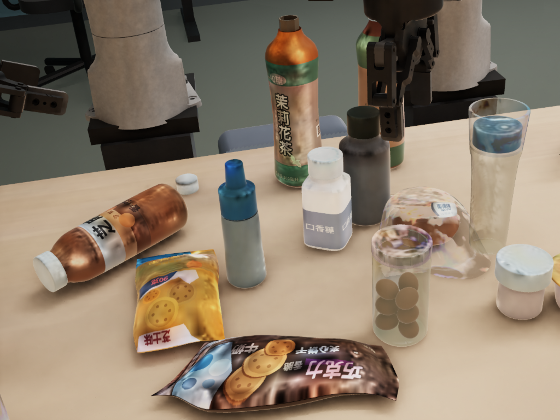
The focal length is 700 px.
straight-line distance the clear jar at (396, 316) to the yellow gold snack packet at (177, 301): 8.4 inches
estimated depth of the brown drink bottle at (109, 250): 29.8 inches
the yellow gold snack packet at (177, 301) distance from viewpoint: 26.9 inches
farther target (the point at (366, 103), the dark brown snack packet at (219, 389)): The point at (366, 103)
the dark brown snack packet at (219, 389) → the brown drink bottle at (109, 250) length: 9.5 inches
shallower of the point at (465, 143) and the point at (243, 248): The point at (243, 248)
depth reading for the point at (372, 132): 30.5 inches
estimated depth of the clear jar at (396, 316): 24.7 inches
